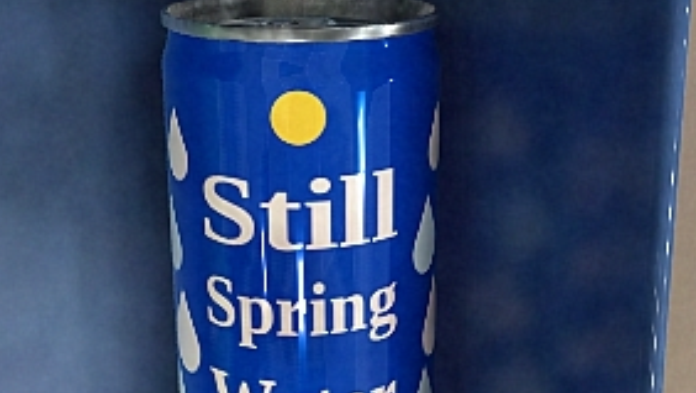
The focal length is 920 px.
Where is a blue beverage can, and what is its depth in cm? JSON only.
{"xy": [285, 228], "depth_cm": 15.7}
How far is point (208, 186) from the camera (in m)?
0.16
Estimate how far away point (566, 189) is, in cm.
15.1
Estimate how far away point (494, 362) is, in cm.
17.7
